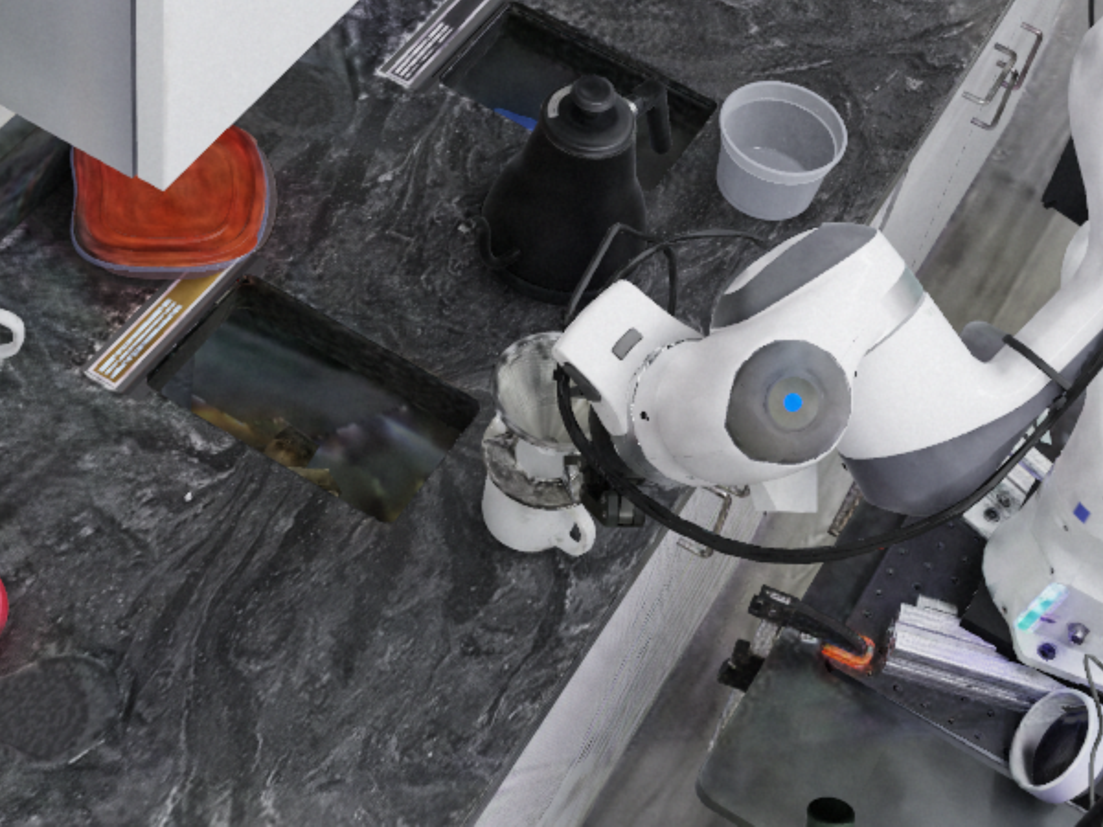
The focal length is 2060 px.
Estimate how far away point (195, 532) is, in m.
1.588
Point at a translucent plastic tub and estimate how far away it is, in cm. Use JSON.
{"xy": [761, 147], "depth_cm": 194.8}
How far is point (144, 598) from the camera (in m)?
1.545
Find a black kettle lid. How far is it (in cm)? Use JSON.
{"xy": [605, 122], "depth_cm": 170.6}
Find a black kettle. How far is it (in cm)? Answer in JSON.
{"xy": [524, 208], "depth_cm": 174.6}
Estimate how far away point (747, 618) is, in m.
2.617
